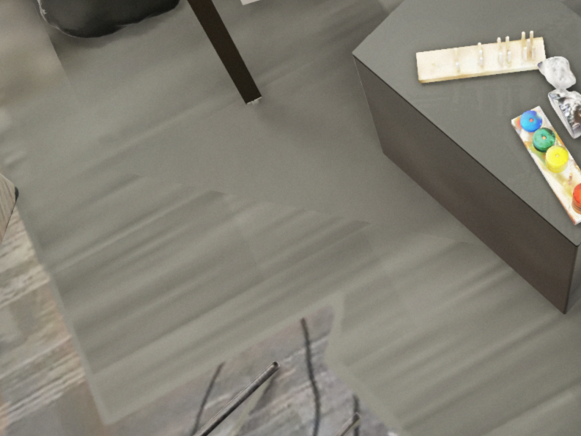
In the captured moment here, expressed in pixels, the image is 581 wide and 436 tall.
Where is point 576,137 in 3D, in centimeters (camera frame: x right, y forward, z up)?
(46.5, 163.6, 13.1)

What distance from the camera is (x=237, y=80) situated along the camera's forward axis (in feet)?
7.108

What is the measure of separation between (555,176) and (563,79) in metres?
0.164

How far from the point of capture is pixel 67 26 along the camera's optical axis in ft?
7.946

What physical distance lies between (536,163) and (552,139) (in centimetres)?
4.7

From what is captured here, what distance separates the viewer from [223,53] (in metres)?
2.060

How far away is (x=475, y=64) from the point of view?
1.711 metres

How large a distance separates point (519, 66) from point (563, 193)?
0.239m

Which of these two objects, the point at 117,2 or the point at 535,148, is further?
the point at 117,2

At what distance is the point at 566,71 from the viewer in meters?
1.652

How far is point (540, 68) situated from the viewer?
66.06 inches

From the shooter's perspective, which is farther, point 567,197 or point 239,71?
point 239,71

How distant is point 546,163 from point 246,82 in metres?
0.794

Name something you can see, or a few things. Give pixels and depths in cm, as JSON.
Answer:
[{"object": "wooden pegboard", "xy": [522, 59], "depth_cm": 169.6}, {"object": "toy board", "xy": [571, 176], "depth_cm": 157.4}, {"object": "crumpled wrapper", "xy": [563, 78], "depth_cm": 164.6}]

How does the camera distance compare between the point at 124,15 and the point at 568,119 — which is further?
the point at 124,15

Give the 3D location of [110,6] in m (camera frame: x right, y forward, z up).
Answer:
(-0.417, 2.389, 0.490)

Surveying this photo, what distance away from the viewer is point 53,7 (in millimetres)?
2424

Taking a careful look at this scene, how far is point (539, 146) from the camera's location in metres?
1.617
